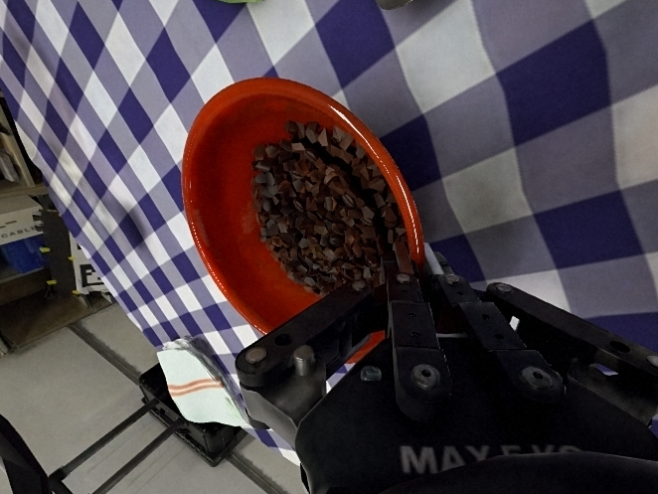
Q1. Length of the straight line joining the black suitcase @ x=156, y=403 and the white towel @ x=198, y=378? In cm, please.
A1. Around 85.1 cm

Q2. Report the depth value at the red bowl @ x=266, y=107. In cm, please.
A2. Around 17.1 cm

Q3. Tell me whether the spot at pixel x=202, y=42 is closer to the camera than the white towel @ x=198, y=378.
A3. Yes

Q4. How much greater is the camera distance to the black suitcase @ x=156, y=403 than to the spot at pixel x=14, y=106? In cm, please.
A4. Around 63.4 cm

